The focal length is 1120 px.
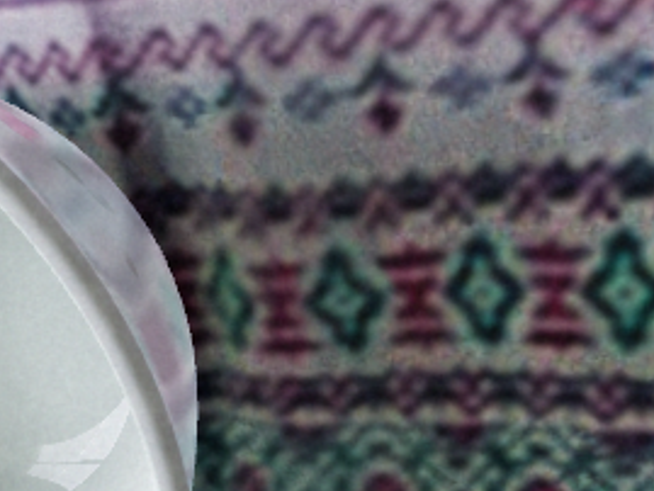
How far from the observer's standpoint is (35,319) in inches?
6.52

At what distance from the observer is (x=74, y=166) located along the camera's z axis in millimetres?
131

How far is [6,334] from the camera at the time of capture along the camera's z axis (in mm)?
168

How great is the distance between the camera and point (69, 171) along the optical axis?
127mm

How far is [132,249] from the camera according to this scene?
5.07 inches

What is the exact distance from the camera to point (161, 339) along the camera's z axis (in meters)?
0.124

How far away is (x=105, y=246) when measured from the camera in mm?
120
